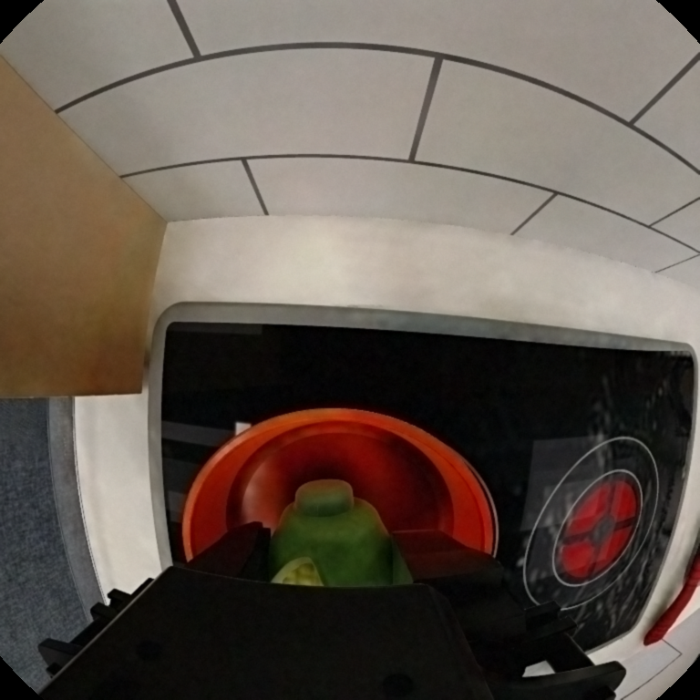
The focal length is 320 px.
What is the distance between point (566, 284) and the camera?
11.4 cm

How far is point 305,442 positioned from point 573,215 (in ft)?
0.413

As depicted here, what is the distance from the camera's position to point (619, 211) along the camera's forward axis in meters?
0.078

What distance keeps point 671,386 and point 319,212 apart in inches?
7.57

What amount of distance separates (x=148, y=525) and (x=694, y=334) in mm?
308

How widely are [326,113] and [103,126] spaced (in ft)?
0.204

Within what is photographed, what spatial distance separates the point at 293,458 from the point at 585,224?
0.457 ft

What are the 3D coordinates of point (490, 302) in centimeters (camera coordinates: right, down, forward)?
(5.4, -1.8, 11.3)

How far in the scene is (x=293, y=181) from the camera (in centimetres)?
9.3

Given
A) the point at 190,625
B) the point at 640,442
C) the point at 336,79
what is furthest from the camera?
the point at 640,442

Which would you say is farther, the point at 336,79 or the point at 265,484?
the point at 265,484

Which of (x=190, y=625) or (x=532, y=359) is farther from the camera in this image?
(x=532, y=359)

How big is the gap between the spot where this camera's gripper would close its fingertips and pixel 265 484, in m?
0.034

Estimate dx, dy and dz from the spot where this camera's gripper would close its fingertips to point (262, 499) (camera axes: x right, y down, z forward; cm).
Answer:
(-2.5, -1.0, 1.8)

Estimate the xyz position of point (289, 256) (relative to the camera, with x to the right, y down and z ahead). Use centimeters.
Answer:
(-2.3, -3.5, 11.4)

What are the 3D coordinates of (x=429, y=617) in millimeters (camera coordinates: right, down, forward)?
(6, 20, 18)

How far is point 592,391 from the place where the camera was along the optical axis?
0.347ft

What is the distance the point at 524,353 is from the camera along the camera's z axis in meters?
0.107

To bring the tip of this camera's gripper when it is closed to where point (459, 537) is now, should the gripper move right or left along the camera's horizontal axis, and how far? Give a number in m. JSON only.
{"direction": "right", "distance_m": 0.042}

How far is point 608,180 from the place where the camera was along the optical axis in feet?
0.216

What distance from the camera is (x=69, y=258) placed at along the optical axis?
0.210ft

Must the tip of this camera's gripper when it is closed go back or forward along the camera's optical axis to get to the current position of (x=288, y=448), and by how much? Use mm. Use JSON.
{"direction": "forward", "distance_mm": 20}

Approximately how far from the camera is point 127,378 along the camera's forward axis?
9.9 cm

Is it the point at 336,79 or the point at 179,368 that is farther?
the point at 179,368

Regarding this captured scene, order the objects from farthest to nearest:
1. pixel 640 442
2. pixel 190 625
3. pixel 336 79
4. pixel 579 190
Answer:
1. pixel 640 442
2. pixel 579 190
3. pixel 336 79
4. pixel 190 625

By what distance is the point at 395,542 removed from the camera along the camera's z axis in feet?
0.227

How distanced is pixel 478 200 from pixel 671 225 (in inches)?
3.34
